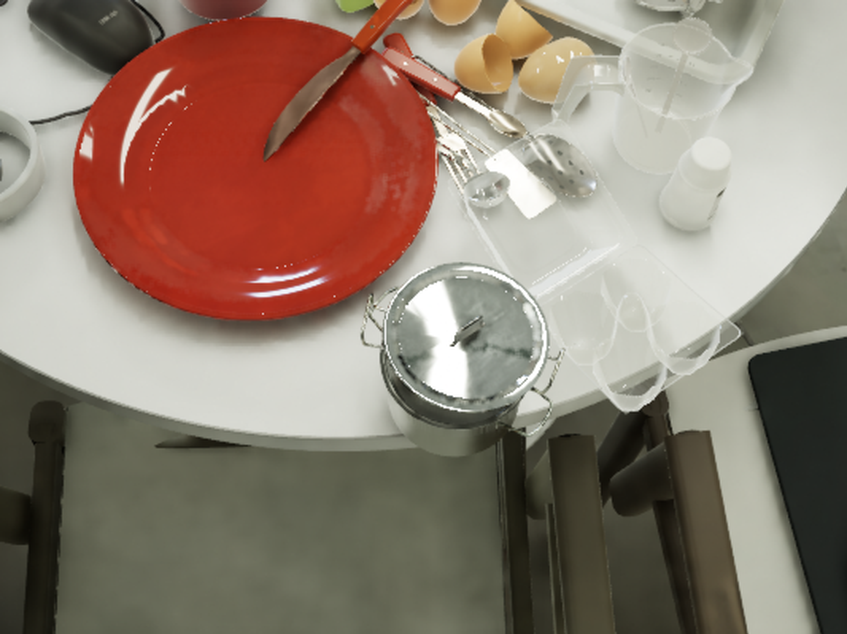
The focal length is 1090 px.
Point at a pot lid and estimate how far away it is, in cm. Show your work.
Location: (429, 326)
Edges: (383, 337), (549, 337)
Size in the image = 549 − 383 = 166 px
Physical size ≈ 10.1 cm
Depth = focal length × physical size ÷ size in the image = 1090 × 10.1 ÷ 166 = 66.3 cm
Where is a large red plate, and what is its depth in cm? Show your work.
Location: (320, 240)
Edges: (73, 168), (438, 168)
Size in the image = 438 − 73 = 365 px
Physical size ≈ 25.7 cm
Depth = focal length × physical size ÷ size in the image = 1090 × 25.7 ÷ 365 = 76.7 cm
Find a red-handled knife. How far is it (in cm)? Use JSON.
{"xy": [331, 72], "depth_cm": 82.2}
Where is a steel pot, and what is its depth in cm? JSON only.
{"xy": [495, 428], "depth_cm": 69.0}
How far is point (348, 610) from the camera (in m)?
1.017
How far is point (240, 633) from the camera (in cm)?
100.4
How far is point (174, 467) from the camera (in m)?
1.029
